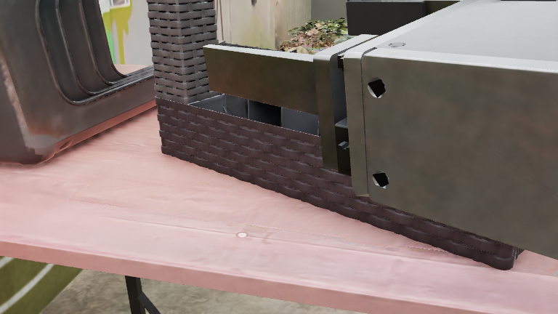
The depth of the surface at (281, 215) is 0.494 meters.
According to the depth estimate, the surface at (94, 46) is 0.709 meters from the camera.
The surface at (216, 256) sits 0.429 meters from the camera.
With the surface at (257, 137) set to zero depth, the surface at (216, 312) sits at 0.961 meters.
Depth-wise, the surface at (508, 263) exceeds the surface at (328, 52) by 0.251 meters.
